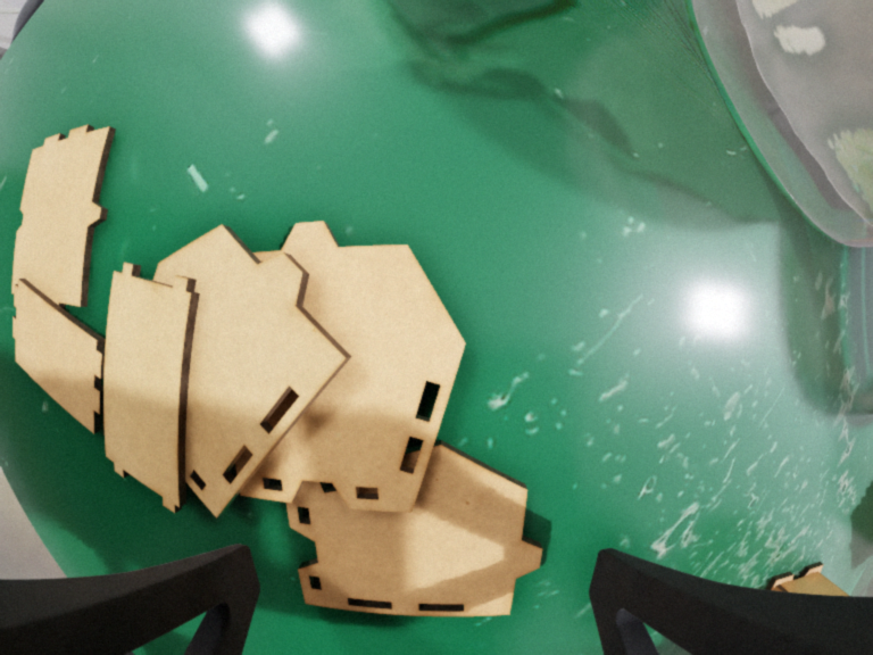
Operator: how far should the hand go to the side and up or down to be in front of the slotted tan panel at pixel <247, 323>
Robot: 0.035m to the left / 0.055m up.
Operator: how far is the point at <21, 412> away from the gripper tips
Robot: Roughly 0.162m.
Operator: how much do we shift the wrist sideways to center the fingers on the narrow tan tabbed panel at pixel <140, 431>
Robot: 0.071m to the left.
Operator: Quick one: gripper-relative move to the tan tabbed panel at pixel <47, 196>, all three components?
Robot: 0.125m to the left / 0.097m up / 0.012m forward.
Operator: For pointing straight at the narrow tan tabbed panel at pixel <140, 431>, is the needed shift up or down in the camera frame?
Robot: Up.
Operator: Please estimate how far the narrow tan tabbed panel at pixel <140, 431> lies ahead of the gripper tips along its pointing axis.
Robot: Roughly 0.007m.
Operator: For alignment with the point at <314, 117>, how should the TCP move sideways and vertically in the tool frame?
Robot: 0.025m to the left / 0.102m up.
